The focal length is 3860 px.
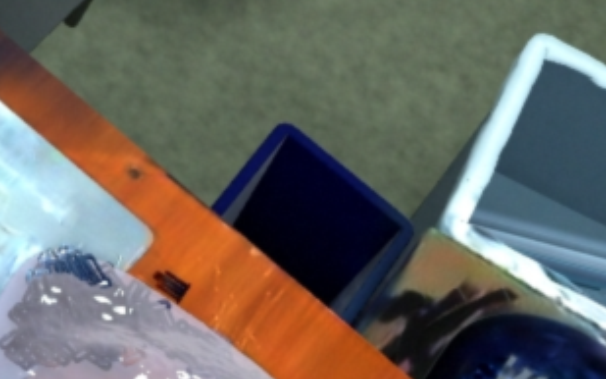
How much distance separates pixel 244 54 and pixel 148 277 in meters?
1.173

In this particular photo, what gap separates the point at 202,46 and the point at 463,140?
0.380 m

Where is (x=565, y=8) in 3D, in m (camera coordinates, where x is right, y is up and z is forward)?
(0.367, 0.252, 5.385)

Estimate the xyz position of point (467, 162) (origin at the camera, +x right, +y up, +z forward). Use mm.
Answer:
(192, 32, 4503)

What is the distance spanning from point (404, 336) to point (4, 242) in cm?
56.3

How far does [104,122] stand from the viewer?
4.080m

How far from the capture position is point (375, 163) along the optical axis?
16.846 feet

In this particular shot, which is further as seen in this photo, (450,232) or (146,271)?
(450,232)

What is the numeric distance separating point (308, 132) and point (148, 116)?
22.6 cm

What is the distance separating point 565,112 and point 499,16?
677mm

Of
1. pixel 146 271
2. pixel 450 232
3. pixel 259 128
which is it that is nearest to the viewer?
pixel 146 271

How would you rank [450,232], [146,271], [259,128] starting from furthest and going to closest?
[259,128], [450,232], [146,271]

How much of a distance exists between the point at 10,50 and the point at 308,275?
0.620 metres

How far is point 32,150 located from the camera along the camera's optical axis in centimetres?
402.2

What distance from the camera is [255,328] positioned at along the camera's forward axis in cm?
402.4

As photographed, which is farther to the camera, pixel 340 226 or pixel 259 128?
pixel 259 128

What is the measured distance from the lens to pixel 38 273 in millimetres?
3929

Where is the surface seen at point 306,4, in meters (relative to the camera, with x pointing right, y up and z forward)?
(0.005, 0.249, 5.222)

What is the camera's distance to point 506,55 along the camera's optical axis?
208.89 inches

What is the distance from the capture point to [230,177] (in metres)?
5.038

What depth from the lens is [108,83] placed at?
16.535 feet

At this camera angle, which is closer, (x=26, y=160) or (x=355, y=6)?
(x=26, y=160)

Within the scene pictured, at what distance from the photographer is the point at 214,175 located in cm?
503.0
